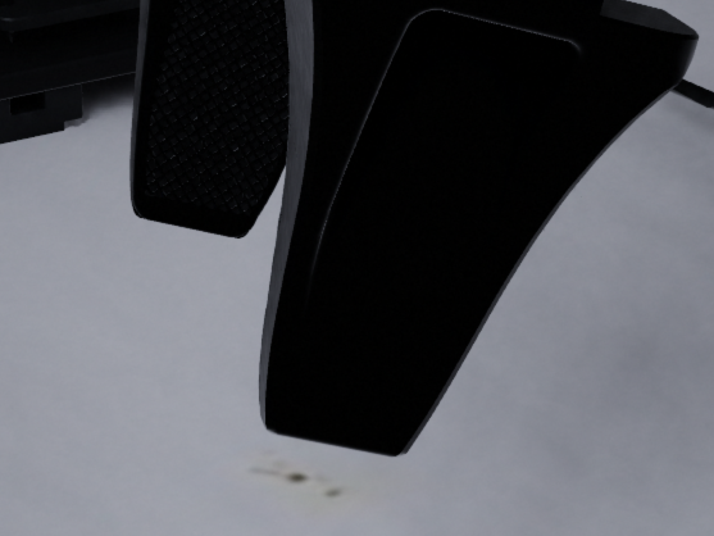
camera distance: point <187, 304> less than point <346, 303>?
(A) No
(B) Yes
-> A
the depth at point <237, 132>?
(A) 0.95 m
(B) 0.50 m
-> B
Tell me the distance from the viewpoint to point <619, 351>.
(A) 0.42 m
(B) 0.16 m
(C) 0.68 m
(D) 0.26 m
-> C
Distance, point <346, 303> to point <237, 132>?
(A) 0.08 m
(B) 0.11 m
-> B
